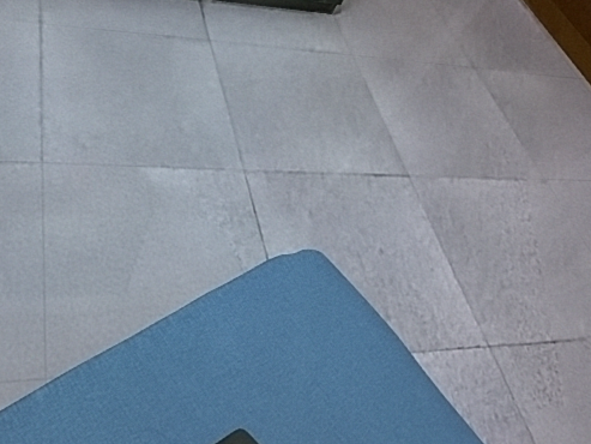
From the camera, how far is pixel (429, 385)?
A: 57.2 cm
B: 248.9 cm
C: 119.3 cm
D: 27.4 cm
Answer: A
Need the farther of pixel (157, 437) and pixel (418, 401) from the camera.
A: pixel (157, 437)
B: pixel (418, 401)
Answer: B
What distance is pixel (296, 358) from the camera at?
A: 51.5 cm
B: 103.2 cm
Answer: A
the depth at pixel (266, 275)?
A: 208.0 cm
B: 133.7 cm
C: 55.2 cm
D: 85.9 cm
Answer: C
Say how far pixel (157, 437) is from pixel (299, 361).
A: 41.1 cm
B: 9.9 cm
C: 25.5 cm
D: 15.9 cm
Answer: D
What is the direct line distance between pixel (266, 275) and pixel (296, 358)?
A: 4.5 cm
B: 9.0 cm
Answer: B
